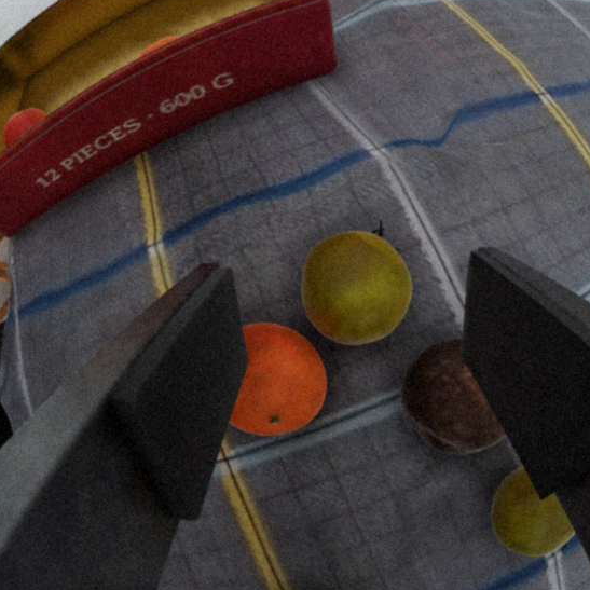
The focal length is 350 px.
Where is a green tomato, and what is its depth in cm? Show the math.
Position in the image: (373, 289)
Edge pixels: (337, 233), (373, 341)
Size in pixels = √((373 − 337)² + (341 − 233)²) = 114 px
Actual size ≈ 3.5 cm
Depth = focal length × actual size ÷ size in pixels = 350 × 3.5 ÷ 114 = 10.7 cm
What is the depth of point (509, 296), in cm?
4.9
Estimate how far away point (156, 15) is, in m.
0.194
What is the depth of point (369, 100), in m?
0.157
